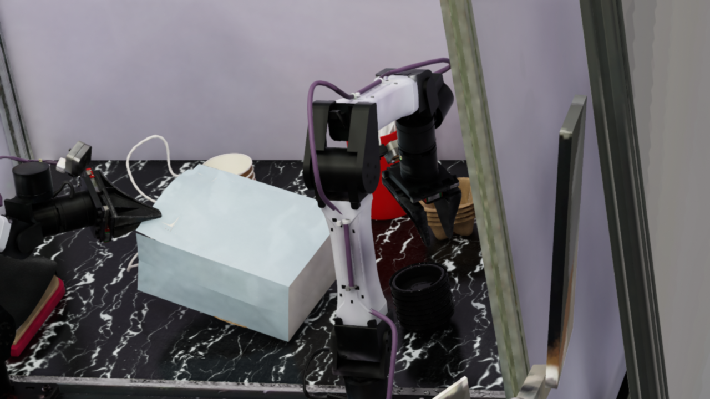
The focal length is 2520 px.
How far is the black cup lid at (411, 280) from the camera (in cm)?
378.0
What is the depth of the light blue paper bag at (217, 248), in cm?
417.0
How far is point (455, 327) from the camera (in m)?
3.85
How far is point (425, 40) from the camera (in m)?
4.24
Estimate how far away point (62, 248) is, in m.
4.28
